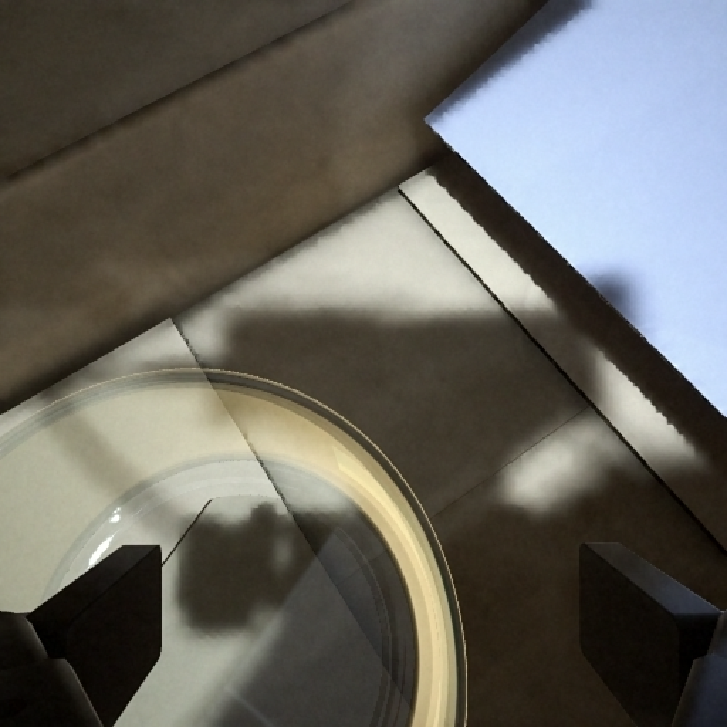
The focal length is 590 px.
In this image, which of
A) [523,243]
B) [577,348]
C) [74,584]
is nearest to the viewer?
[74,584]

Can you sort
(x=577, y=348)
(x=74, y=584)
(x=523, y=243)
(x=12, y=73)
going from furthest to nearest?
(x=523, y=243)
(x=577, y=348)
(x=12, y=73)
(x=74, y=584)

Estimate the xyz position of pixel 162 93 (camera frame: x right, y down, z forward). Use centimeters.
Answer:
(-6.0, -8.1, 17.7)

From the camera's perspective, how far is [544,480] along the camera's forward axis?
22.0 centimetres

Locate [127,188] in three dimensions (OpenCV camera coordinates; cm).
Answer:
(-7.9, -5.9, 19.8)

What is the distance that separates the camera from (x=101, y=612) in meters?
0.086

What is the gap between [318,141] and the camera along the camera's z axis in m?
0.232

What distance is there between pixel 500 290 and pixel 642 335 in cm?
7.0

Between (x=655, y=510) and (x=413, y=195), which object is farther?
(x=413, y=195)

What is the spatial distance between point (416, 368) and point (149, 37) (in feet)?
0.483

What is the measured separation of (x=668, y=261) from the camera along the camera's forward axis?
19.3cm

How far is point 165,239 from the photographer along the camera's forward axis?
0.739 feet

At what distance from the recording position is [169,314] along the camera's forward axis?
0.261m

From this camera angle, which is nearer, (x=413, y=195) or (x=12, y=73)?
(x=12, y=73)

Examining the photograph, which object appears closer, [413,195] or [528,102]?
[528,102]

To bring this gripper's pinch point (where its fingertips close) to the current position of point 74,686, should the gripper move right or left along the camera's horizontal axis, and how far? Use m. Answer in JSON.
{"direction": "left", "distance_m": 0.025}

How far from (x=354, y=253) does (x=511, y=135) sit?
0.275ft

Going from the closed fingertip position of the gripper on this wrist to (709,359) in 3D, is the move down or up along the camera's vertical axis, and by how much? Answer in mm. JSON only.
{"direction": "up", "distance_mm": 45}

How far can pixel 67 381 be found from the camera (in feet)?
0.802

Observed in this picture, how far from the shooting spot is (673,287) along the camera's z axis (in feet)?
0.627

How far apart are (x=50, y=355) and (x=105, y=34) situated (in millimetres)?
142

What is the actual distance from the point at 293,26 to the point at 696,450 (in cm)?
20.1

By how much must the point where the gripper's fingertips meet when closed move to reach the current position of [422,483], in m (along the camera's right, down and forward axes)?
(0.021, 0.001, 0.099)

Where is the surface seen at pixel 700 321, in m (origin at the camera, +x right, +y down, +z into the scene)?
(0.106, -0.013, 0.186)

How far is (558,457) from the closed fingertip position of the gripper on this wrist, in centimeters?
12.3

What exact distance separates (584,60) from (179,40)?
0.148 m

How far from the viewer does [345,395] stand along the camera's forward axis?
240 mm
